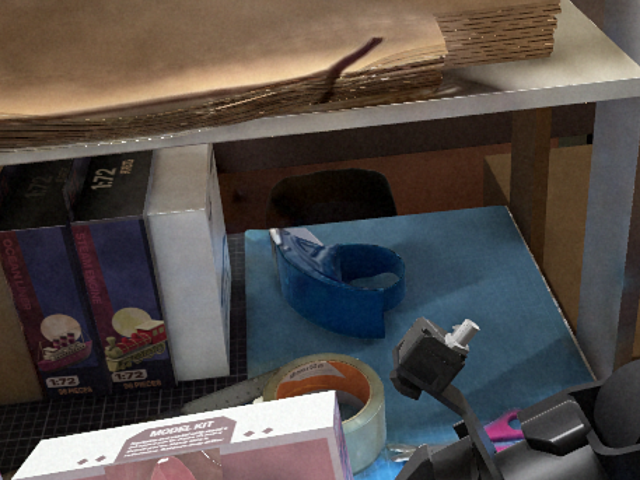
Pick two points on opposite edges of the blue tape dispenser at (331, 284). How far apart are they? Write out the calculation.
Physical size ≈ 8.8 cm
Endpoints: (322, 327), (341, 243)
Apparent size = √((341 - 322)² + (327 - 243)²) = 86 px
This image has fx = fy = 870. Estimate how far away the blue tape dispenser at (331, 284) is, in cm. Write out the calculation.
Depth = focal length · physical size / apparent size = 870 · 8.8 / 86 = 89.0 cm
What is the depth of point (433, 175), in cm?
141.3
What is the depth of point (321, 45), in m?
0.569
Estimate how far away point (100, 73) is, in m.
0.595
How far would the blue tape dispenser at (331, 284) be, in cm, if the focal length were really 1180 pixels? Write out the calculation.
Depth = focal length · physical size / apparent size = 1180 · 8.8 / 86 = 120.7 cm
